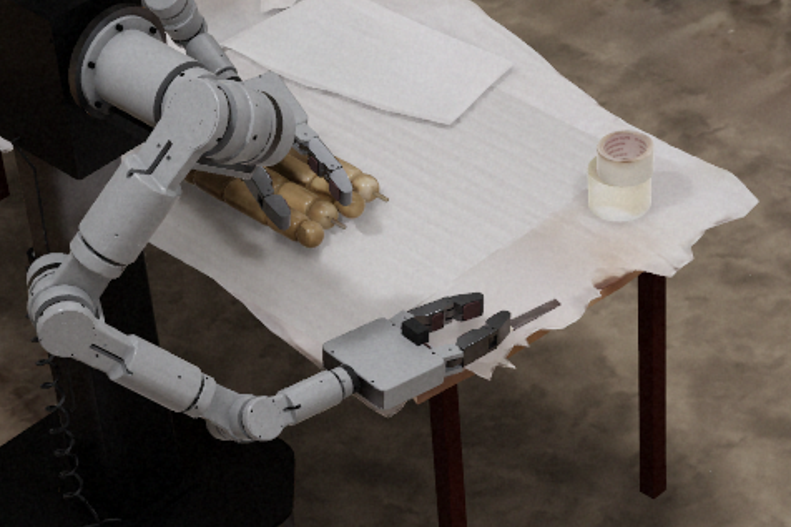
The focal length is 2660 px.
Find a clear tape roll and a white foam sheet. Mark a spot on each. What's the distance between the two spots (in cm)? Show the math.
Clear tape roll: pixel (620, 177), depth ~ 433.0 cm
White foam sheet: pixel (397, 73), depth ~ 473.2 cm
Offset across the image ~ 43.7 cm
Depth offset = 473.2 - 433.0 = 40.2 cm
Total distance = sqrt(offset across the image**2 + depth offset**2) = sqrt(43.7**2 + 40.2**2) = 59.4 cm
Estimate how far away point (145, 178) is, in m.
3.713
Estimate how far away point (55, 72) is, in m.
3.857
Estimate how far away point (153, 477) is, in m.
4.531
